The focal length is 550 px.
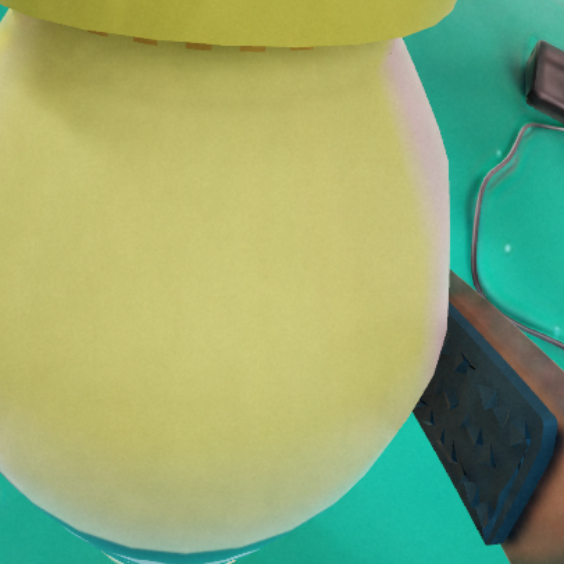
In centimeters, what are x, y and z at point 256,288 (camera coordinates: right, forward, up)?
(-0.2, 3.5, 0.0)

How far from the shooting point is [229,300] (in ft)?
0.11

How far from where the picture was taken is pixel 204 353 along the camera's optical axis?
0.04 m

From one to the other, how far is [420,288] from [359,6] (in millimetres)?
26

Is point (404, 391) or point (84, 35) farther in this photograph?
point (404, 391)

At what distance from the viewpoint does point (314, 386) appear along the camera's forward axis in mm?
41

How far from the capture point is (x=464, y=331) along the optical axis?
6.8 centimetres

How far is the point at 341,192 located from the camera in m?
0.04

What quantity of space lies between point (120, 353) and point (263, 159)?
1.6 centimetres

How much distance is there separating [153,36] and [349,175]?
0.053 feet

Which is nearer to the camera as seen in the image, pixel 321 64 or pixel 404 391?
pixel 321 64

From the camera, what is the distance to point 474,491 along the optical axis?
0.06 metres

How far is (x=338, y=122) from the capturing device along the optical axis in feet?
0.11

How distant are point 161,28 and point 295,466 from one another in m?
0.04

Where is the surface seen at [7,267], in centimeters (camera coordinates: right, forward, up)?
(-1.9, 3.5, 0.1)

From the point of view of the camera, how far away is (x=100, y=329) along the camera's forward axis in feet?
0.11
